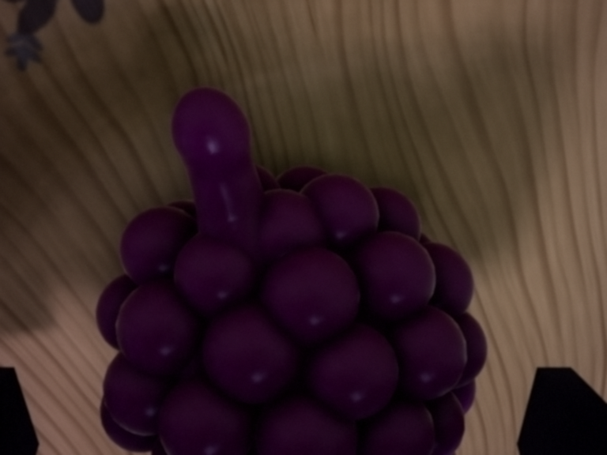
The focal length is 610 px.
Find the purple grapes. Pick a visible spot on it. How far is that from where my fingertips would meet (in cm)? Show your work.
Where the fingertips would meet: at (277, 406), depth: about 11.3 cm
Purple grapes: at (236, 366), depth: about 8.3 cm
Forward = object depth - fingertip depth = 8.3 - 11.3 = -3.0 cm
Right of the fingertips: about -0.4 cm
Down from the fingertips: about -1.4 cm
Total distance = sqrt(forward^2 + right^2 + down^2) = sqrt((-3.0)^2 + (-0.4)^2 + (-1.4)^2) = 3.3 cm
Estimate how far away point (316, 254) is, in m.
0.09
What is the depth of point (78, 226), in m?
0.12
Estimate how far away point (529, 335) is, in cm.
16.8
